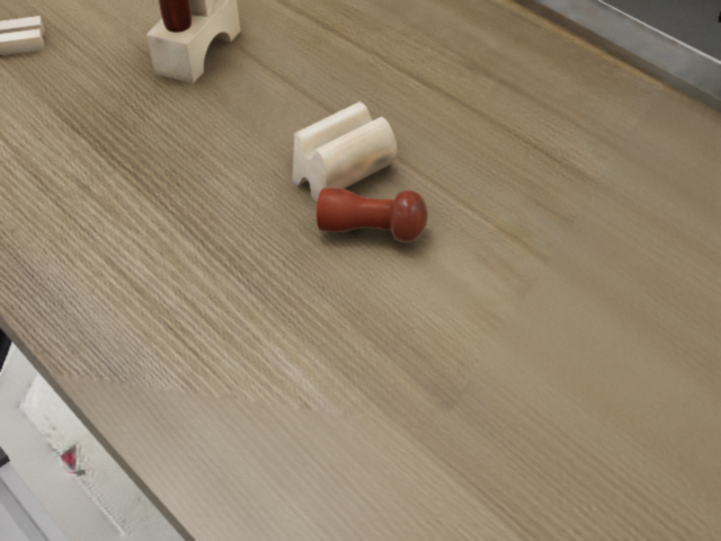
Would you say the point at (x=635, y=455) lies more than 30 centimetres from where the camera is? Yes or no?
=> yes
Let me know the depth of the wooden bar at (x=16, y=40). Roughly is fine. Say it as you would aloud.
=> seventy-one centimetres
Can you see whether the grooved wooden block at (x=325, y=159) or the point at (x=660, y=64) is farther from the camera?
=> the point at (x=660, y=64)
